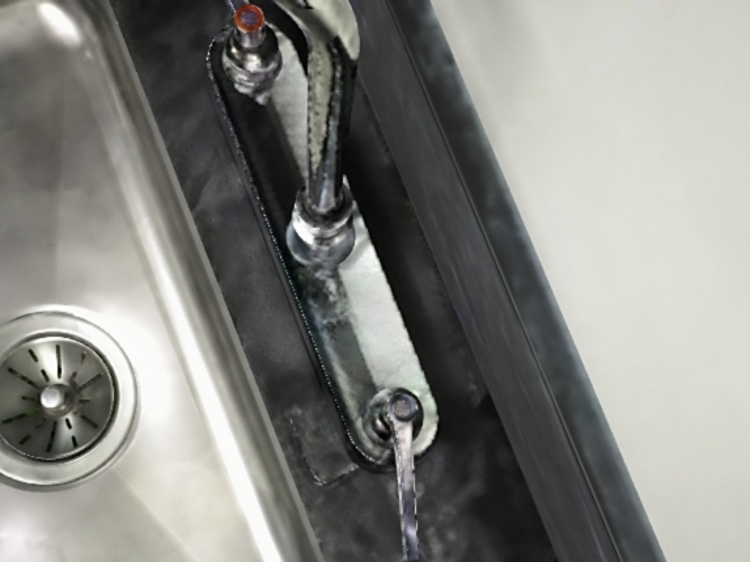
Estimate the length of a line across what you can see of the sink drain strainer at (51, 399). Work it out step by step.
Real size ~ 8.3 cm
Edge pixels: (51, 337), (51, 459)
Apparent size = 459 - 337 = 122 px
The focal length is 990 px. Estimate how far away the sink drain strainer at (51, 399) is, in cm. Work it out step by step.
Depth = focal length * real size / apparent size = 990 * 8.3 / 122 = 67.4 cm
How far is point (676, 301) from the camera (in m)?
0.326
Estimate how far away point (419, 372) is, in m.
0.509
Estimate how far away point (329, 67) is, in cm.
30.7
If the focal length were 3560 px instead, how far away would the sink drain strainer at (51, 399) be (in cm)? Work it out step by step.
Depth = focal length * real size / apparent size = 3560 * 8.3 / 122 = 242.2 cm
